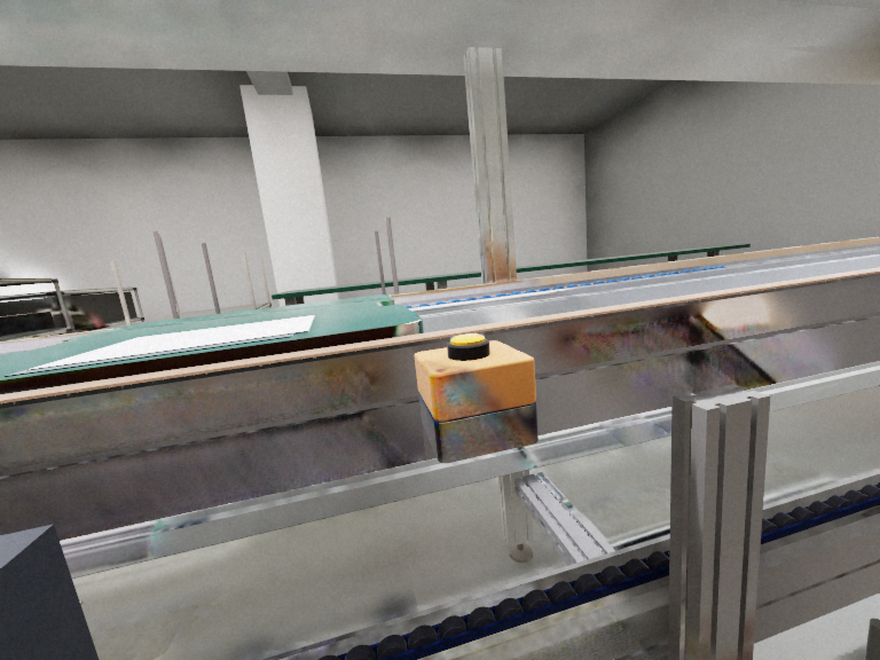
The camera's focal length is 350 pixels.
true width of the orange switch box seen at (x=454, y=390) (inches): 3
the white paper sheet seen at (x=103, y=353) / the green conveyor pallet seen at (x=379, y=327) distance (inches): 10
